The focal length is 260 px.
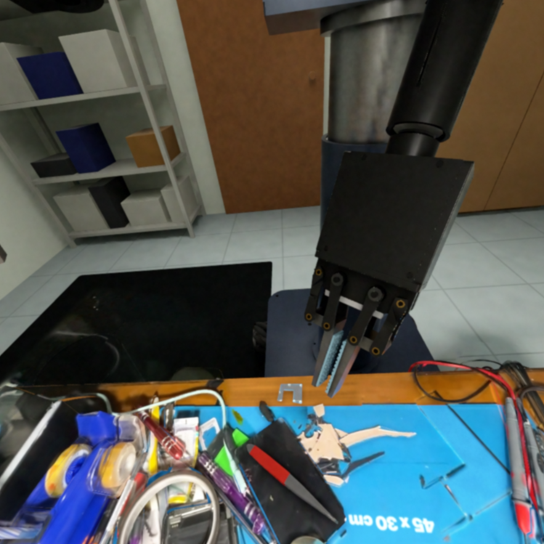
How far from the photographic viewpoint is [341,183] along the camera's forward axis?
0.223m

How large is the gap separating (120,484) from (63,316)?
5.034ft

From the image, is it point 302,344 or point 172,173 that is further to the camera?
point 172,173

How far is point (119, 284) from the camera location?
5.265ft

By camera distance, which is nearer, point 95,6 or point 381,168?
point 381,168

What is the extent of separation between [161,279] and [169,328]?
450mm

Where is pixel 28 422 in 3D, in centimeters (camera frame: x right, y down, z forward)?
(-26.3, 16.3, 26.8)

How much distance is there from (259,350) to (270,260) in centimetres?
76.3

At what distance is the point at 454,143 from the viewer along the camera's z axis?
154.6 centimetres

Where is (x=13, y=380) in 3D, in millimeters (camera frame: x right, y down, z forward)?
(-1136, 479, 1102)

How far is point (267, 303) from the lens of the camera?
132.6cm

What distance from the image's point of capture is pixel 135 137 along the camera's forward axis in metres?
1.650

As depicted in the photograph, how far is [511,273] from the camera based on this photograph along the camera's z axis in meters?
1.322

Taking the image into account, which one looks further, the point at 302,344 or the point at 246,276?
the point at 246,276

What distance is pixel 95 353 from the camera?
2.741ft

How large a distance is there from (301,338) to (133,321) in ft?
3.152

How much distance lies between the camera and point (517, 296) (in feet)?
3.932
